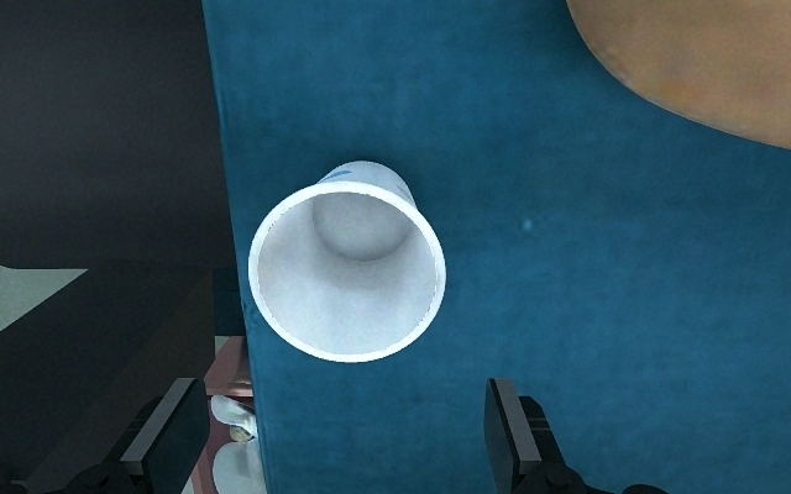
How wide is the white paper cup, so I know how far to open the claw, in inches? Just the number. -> 2.9
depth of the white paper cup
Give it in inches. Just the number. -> 10.8
